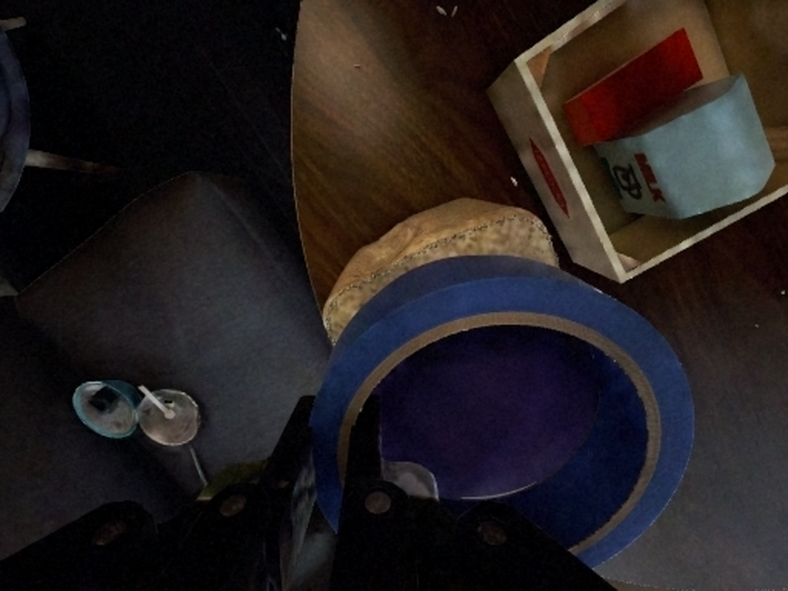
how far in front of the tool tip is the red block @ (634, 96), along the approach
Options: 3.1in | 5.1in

5.1in

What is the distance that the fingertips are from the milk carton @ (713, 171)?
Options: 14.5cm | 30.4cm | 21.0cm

21.0cm

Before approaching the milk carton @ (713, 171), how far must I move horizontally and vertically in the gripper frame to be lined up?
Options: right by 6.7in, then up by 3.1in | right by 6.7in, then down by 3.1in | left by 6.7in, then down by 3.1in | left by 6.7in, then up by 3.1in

right by 6.7in, then up by 3.1in

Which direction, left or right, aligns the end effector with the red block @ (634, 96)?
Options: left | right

right

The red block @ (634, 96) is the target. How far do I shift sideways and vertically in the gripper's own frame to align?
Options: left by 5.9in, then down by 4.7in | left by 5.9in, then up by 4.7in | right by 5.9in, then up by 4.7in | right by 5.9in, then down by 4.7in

right by 5.9in, then up by 4.7in

